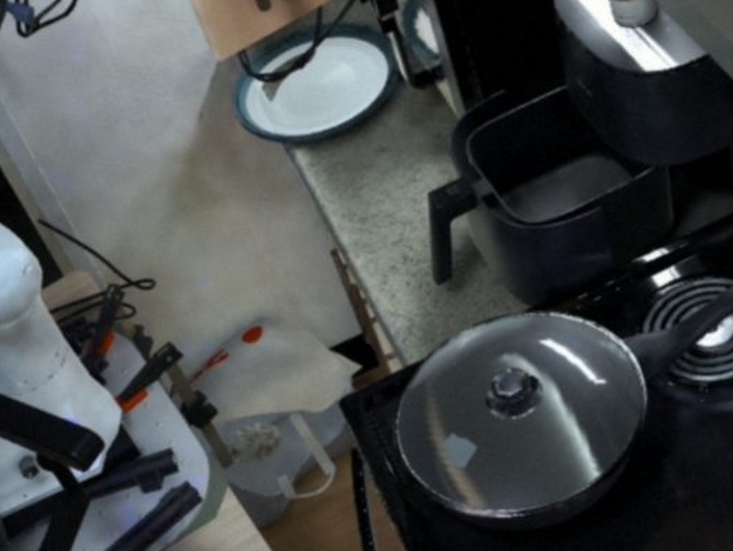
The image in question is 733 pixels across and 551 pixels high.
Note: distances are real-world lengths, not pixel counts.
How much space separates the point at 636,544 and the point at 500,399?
201 millimetres

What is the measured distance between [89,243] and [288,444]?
612 millimetres

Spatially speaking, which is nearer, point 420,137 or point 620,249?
point 620,249

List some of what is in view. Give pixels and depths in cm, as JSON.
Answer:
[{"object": "glass pan lid", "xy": [527, 440], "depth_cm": 155.9}]

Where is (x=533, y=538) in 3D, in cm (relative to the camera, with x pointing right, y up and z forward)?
(17.4, -27.5, 159.6)

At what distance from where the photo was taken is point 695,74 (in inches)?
66.00

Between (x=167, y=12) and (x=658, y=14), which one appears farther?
(x=167, y=12)

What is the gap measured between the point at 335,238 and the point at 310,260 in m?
0.754

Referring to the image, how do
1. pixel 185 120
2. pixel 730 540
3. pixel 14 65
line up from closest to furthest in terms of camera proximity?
pixel 730 540 → pixel 14 65 → pixel 185 120

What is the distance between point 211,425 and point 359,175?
1.339ft

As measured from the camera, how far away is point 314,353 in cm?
277.3

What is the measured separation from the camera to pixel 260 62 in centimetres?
236.1

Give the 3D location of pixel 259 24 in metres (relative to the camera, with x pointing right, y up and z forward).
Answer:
(-0.097, 0.227, 1.384)

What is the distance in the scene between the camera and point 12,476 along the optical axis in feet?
6.191

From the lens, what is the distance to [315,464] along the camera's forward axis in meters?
2.911

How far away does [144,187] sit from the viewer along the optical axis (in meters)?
2.588

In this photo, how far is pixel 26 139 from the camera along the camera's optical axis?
244.8 cm

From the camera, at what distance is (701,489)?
1.582 metres
